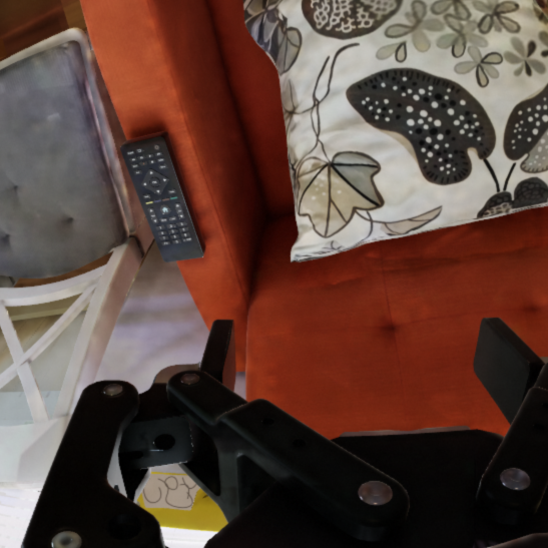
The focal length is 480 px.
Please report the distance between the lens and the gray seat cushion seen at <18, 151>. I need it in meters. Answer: 0.726 meters.
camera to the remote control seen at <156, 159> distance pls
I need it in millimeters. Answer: 502 millimeters.
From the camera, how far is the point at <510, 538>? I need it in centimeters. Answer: 6.4 centimeters.
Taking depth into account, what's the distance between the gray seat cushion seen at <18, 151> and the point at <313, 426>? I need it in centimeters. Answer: 65.1 centimeters.
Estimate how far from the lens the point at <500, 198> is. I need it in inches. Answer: 19.7 inches.
